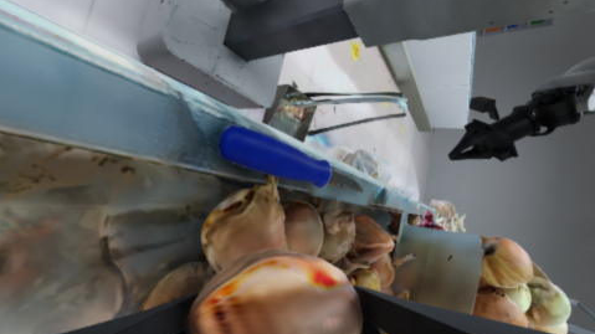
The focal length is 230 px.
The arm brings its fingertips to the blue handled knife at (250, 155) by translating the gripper 17 mm left, 67 mm up and 48 mm forward.
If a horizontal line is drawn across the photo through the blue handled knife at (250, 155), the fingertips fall below it.
